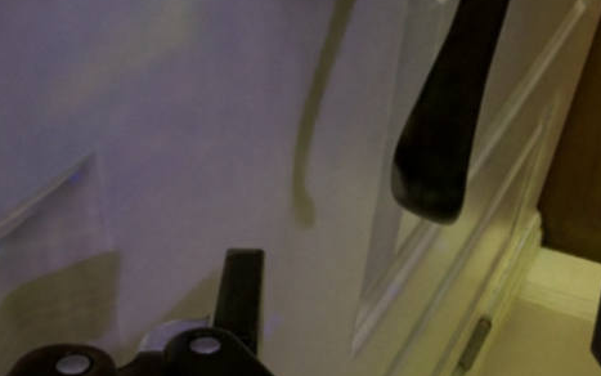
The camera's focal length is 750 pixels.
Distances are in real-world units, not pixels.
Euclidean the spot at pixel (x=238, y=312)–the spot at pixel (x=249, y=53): 0.092 m.
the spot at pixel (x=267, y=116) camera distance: 0.223 m.
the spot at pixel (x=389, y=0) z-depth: 0.277 m.
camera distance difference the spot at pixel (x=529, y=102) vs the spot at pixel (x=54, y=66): 0.568 m.
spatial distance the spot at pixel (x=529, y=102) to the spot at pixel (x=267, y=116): 0.537 m.
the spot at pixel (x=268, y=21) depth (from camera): 0.203 m.
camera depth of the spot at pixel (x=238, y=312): 0.128 m.
